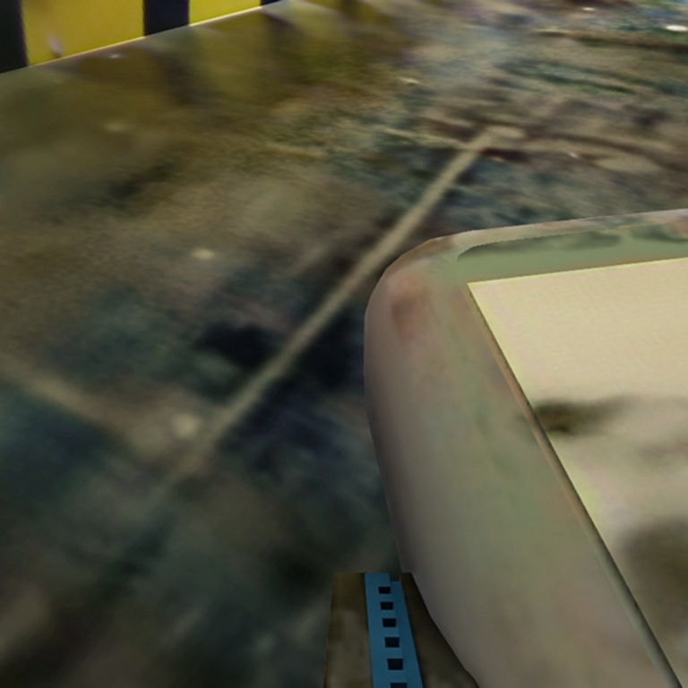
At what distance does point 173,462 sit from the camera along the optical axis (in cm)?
19.7

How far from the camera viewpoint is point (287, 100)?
20.95 inches

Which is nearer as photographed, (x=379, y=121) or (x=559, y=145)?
(x=559, y=145)

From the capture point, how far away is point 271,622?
0.154 m

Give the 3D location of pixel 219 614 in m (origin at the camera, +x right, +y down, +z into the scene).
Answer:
(-0.040, 0.087, 0.155)

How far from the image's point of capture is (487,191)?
37.4 cm

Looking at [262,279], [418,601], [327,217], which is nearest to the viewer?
[418,601]

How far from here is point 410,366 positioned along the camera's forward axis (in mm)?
88

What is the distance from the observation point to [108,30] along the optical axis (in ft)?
2.347

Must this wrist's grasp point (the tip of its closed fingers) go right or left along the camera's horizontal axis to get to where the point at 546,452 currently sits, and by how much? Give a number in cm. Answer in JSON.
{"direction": "right", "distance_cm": 2.2}

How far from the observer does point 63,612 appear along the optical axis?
156mm

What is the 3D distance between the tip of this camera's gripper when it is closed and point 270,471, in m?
0.117

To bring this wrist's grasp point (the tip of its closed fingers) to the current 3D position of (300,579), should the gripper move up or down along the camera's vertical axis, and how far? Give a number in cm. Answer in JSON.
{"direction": "down", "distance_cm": 2.9}

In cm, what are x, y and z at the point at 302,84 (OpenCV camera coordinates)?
(-4.9, -30.7, 57.6)

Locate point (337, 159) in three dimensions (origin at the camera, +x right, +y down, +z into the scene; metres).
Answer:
(-0.006, -0.159, 0.418)

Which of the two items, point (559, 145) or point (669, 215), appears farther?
point (559, 145)

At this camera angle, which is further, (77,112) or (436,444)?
(77,112)

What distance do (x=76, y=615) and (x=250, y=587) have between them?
0.055 metres

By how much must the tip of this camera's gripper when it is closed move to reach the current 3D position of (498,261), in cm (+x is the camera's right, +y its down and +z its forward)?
(2.6, -6.8, 1.9)

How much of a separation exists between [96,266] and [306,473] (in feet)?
0.655

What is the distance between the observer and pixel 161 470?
0.194 m

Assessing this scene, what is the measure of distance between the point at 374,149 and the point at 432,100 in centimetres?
15.2

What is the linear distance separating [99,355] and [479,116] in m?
0.434

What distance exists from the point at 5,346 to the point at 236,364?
0.393ft

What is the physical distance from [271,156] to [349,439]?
0.304 meters

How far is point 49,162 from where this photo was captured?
1.350ft

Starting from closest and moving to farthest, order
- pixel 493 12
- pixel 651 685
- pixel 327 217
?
pixel 651 685, pixel 327 217, pixel 493 12
